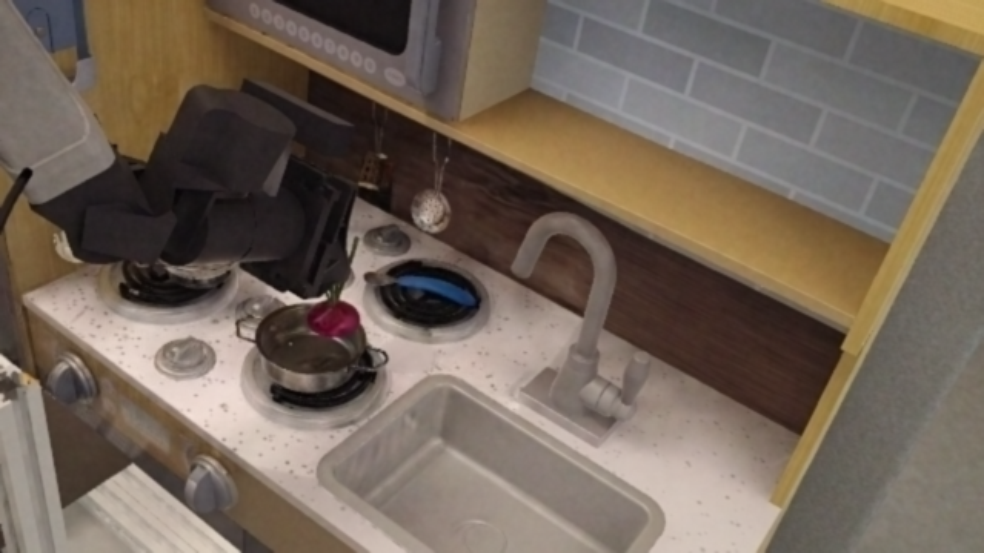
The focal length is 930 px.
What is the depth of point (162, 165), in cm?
61.0
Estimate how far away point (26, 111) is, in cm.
52.1
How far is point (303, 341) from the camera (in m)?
0.877
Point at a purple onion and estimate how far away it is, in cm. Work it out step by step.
Pixel: (323, 318)
Endpoints: (307, 327), (352, 304)
Size in pixels = sqrt((352 - 307)^2 + (327 - 304)^2) = 51 px
Physical size: about 4.4 cm
Distance = focal length * physical size / size in pixels = 930 * 4.4 / 51 = 80.2 cm
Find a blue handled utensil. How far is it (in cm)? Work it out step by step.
Pixel: (446, 289)
Endpoints: (364, 273), (473, 297)
Size in pixels = sqrt((473 - 364)^2 + (297 - 273)^2) = 112 px
Physical size: about 11.7 cm
Distance = focal length * physical size / size in pixels = 930 * 11.7 / 112 = 97.2 cm
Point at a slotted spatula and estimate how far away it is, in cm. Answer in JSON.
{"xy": [368, 174], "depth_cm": 103.5}
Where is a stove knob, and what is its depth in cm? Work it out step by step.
Pixel: (212, 490)
Endpoints: (186, 486), (227, 486)
Size in pixels = 227 - 186 = 41 px
Physical size: about 3.4 cm
Distance = focal length * physical size / size in pixels = 930 * 3.4 / 41 = 77.1 cm
